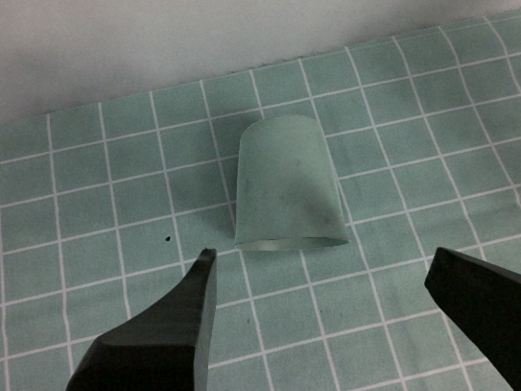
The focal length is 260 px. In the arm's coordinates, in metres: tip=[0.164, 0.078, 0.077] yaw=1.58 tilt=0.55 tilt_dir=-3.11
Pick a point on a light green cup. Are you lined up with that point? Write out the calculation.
Light green cup: at (269, 164)
Spot straight below the gripper: (283, 257)
Gap right in the image ≈ -0.019 m
Gap up in the image ≈ 0.057 m
Image right, in the arm's axes = (cos(yaw), sin(yaw)) = (cos(1.58), sin(1.58)) = (-0.009, 1.000)
Image up, in the arm's axes = (-sin(yaw), cos(yaw)) = (-1.000, -0.009)
Move = gap right · image right + gap up · image up = -0.019 · (-0.009, 1.000) + 0.057 · (-1.000, -0.009) = (-0.057, -0.020) m
Goal = tip + move = (0.164, 0.078) + (-0.057, -0.020) = (0.107, 0.058) m
Length of the move = √((-0.057)² + (-0.020)²) = 0.060 m
Lined up (within 0.02 m)? 0.060 ≥ 0.02, so no
